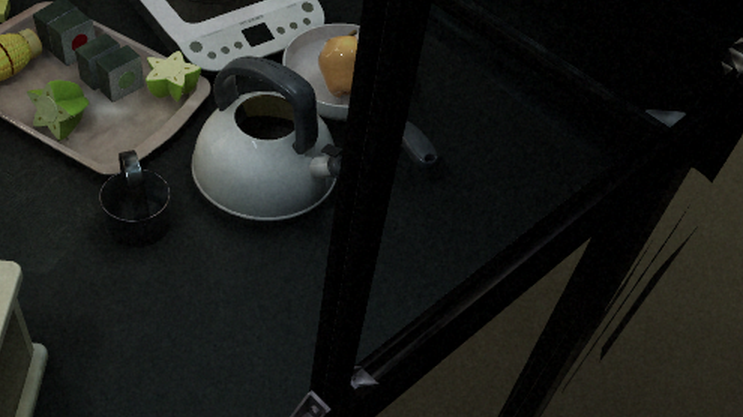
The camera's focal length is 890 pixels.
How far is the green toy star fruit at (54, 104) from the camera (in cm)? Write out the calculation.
Physical size ≈ 5.0 cm
Opposite edges: (30, 90), (80, 119)
Size in the image = √((80 − 30)² + (119 − 90)²) = 58 px
Distance from the camera = focal length × physical size / size in the image = 890 × 5.0 / 58 = 76.7 cm
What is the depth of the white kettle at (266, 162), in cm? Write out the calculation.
Physical size ≈ 13.5 cm
Opposite edges: (247, 226), (294, 70)
Size in the image = √((294 − 247)² + (226 − 70)²) = 163 px
Distance from the camera = focal length × physical size / size in the image = 890 × 13.5 / 163 = 73.7 cm
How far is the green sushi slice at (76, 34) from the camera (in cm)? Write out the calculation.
Physical size ≈ 4.3 cm
Opposite edges: (52, 47), (92, 27)
Size in the image = √((92 − 52)² + (47 − 27)²) = 45 px
Distance from the camera = focal length × physical size / size in the image = 890 × 4.3 / 45 = 85.0 cm
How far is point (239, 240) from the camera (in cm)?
74.2
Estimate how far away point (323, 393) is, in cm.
60.2
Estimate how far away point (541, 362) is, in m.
1.317
